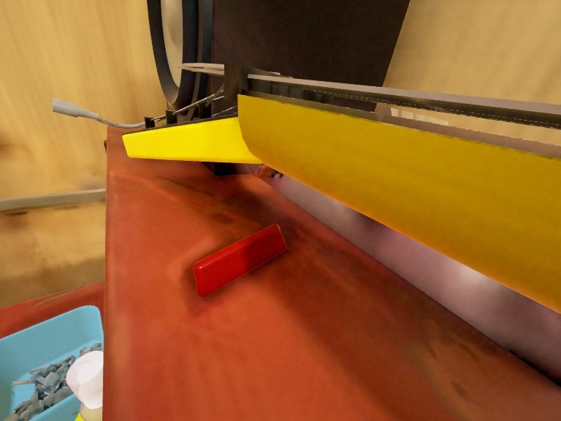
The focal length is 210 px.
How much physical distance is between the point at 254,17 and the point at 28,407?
41.0 cm

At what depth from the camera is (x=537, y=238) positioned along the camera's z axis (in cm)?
2.1

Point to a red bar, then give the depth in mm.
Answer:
[204, 269], 67 mm

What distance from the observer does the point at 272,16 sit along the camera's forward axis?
0.143 meters

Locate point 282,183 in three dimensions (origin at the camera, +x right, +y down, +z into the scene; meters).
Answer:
(0.001, -0.022, 0.163)

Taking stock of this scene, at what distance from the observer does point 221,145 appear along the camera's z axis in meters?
0.069

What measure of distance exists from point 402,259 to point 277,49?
16.6 centimetres

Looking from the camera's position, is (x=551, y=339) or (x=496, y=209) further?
(x=551, y=339)

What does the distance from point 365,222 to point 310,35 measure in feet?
0.510

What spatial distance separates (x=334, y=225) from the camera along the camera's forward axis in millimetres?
125

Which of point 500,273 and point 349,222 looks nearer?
point 500,273

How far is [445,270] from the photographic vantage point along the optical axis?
0.284 ft

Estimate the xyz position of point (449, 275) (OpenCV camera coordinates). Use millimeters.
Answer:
(70, 27, 86)

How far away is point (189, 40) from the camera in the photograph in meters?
0.139

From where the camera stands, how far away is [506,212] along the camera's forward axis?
0.022 metres

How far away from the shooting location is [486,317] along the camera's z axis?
76mm

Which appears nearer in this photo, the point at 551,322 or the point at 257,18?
the point at 551,322

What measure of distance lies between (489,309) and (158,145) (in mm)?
152
